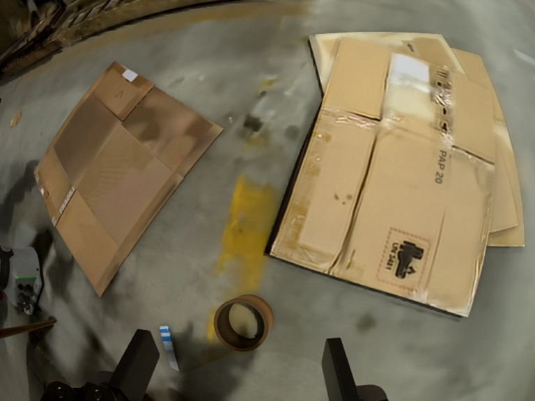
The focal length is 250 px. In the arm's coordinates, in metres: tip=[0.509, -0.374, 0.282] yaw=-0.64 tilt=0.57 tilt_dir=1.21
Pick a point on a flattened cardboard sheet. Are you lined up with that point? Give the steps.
Flattened cardboard sheet: at (385, 214)
Spot straight below the gripper: (290, 284)
Offset right in the image: about 0.167 m
Offset up in the image: about 0.113 m
Image right, in the arm's axes = (cos(yaw), sin(yaw)) = (cos(-0.64), sin(-0.64)) = (0.802, -0.597)
Image up, in the arm's axes = (-sin(yaw), cos(yaw)) = (0.597, 0.802)
Move = offset right * image right + offset up * image up = 0.167 * (0.802, -0.597) + 0.113 * (0.597, 0.802) = (0.201, -0.009) m
Target = tip + move = (0.509, -0.374) + (0.201, -0.009) = (0.710, -0.383) m
Distance to move = sqrt(0.201^2 + (-0.009)^2) = 0.201 m
Lined up (within 0.02 m)? 0.201 >= 0.02, so no
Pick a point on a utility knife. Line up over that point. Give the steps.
Utility knife: at (168, 342)
Spot straight below the gripper: (290, 284)
Offset right in the image: about -0.234 m
Offset up in the image: about -0.131 m
Image right, in the arm's axes = (cos(yaw), sin(yaw)) = (cos(-0.64), sin(-0.64)) = (0.802, -0.597)
Image up, in the arm's axes = (-sin(yaw), cos(yaw)) = (0.597, 0.802)
Move = offset right * image right + offset up * image up = -0.234 * (0.802, -0.597) + (-0.131) * (0.597, 0.802) = (-0.266, 0.035) m
Target = tip + move = (0.509, -0.374) + (-0.266, 0.035) = (0.243, -0.339) m
Distance to move = sqrt((-0.266)^2 + 0.035^2) = 0.268 m
Already lined up (within 0.02 m)? 0.268 >= 0.02, so no
